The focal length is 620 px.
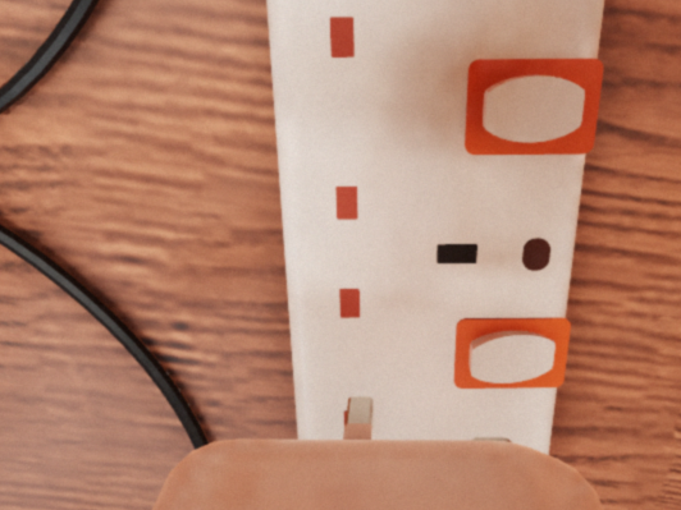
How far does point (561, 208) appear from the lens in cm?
12.0

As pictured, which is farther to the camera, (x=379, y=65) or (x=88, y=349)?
(x=88, y=349)

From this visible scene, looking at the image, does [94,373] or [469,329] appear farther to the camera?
[94,373]

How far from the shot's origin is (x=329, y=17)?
0.109 meters

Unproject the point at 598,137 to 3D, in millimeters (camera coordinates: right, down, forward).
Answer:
(61, -28, 143)

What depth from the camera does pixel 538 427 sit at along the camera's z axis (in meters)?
0.140

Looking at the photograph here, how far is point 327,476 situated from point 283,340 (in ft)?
0.315

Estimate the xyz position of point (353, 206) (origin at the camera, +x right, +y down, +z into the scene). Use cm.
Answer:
(0.3, -1.0, 12.2)

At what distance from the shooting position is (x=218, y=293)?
6.47 inches

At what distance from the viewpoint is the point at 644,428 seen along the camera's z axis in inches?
6.86

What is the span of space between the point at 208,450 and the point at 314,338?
56 millimetres

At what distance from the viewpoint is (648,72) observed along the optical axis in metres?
0.137

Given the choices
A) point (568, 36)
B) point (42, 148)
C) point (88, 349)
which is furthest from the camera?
point (88, 349)

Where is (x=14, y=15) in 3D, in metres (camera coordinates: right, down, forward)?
(-0.071, -0.053, 0.140)

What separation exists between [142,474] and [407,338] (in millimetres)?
104

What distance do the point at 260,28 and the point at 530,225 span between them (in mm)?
73

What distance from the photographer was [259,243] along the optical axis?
0.158m

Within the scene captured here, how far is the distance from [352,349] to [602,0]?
8.4 cm

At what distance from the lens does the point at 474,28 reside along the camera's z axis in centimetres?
10.8

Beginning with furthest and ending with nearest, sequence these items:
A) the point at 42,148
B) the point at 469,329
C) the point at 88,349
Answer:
1. the point at 88,349
2. the point at 42,148
3. the point at 469,329

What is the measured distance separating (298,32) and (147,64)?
1.92 inches

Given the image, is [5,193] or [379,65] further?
[5,193]

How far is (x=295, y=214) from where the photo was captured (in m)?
0.123
